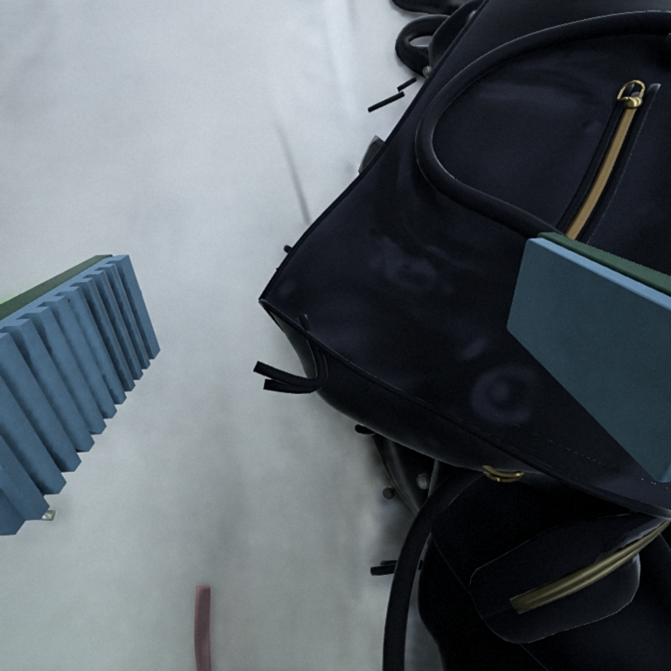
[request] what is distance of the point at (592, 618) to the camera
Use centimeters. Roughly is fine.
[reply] ~14 centimeters
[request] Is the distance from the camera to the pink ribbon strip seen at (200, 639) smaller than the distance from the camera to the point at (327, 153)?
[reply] yes
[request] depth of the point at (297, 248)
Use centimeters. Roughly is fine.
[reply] ~22 centimeters
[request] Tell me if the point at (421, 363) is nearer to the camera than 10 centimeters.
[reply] no
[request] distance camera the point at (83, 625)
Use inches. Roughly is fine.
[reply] ~9 inches
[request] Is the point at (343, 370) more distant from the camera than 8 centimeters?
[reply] yes
